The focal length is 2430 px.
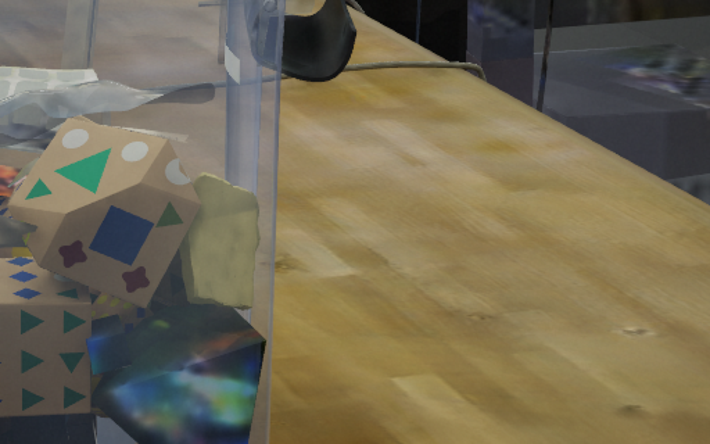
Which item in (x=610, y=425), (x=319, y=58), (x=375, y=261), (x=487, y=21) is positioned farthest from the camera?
(x=487, y=21)

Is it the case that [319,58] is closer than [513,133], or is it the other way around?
[319,58]

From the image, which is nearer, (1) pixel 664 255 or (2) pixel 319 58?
(2) pixel 319 58

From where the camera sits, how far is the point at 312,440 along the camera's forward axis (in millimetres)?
1279

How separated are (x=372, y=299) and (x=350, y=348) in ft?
0.304

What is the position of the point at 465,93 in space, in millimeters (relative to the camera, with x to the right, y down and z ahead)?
(92, -107, 2018)

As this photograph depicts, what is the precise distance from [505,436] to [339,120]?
0.679 metres

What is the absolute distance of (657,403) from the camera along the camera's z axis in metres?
1.335

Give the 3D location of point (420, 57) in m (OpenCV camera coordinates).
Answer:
(0.058, -0.145, 2.145)

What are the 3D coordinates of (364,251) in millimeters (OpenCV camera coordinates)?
(6, 20, 1597)

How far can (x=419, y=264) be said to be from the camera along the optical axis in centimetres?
157.2

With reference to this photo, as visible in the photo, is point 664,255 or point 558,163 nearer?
point 664,255

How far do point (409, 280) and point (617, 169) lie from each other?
1.018ft

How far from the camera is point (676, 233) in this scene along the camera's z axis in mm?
1640

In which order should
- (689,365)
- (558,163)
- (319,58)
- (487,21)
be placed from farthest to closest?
(487,21) → (558,163) → (689,365) → (319,58)

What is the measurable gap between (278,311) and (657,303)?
0.235 metres

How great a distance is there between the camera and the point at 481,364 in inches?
54.83

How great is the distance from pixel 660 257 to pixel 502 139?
311 mm

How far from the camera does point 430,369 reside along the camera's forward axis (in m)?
1.383

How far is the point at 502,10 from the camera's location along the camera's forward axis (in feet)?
10.708

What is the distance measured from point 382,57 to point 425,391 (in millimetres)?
830

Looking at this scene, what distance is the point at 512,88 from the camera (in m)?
3.300

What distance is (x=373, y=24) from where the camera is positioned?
7.471 feet
